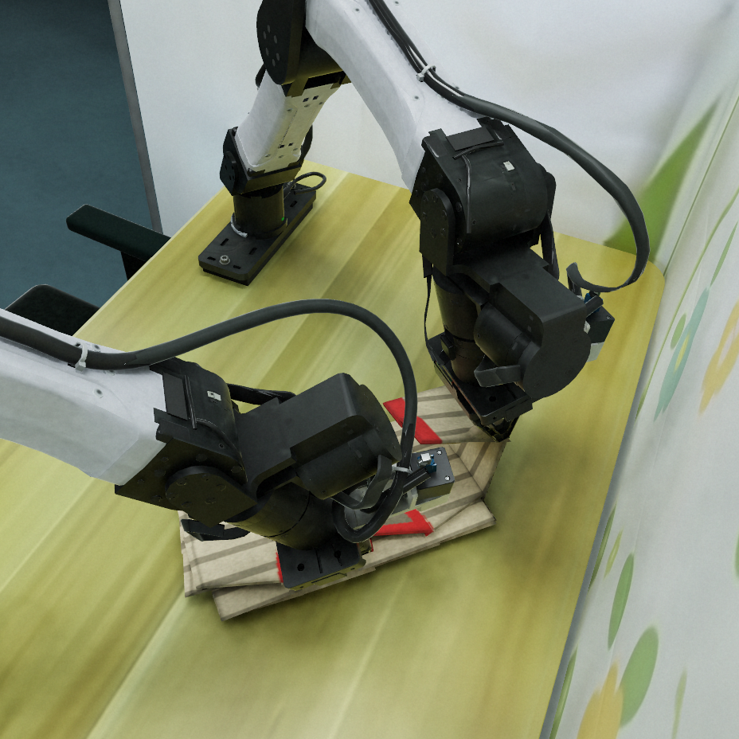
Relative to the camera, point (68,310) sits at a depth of 132.5 centimeters.
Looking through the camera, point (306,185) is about 112.2 centimeters away.
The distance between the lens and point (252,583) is 68.1 centimeters.
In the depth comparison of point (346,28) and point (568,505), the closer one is point (346,28).
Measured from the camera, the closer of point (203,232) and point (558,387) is point (558,387).
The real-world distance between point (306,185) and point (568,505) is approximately 59.7 centimeters.
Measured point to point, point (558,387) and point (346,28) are 30.2 centimeters apart.
